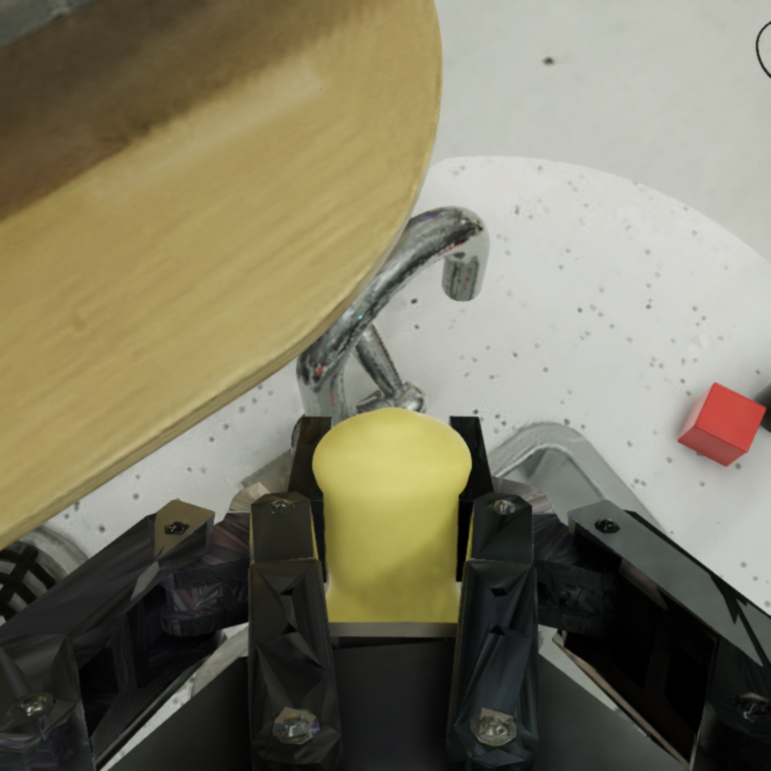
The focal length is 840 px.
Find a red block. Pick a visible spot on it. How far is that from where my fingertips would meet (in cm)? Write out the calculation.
Where the fingertips would meet: at (390, 451), depth: about 20.5 cm
Red block: at (714, 435), depth: about 44.1 cm
Ahead = object depth - fingertip depth = 44.1 - 20.5 = 23.6 cm
Right of the fingertips: about 17.2 cm
Down from the fingertips: about 1.0 cm
Straight-line distance = sqrt(ahead^2 + right^2 + down^2) = sqrt(23.6^2 + 17.2^2 + 1.0^2) = 29.2 cm
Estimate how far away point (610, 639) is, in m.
0.158
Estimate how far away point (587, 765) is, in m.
0.110
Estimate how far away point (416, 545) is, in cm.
16.5
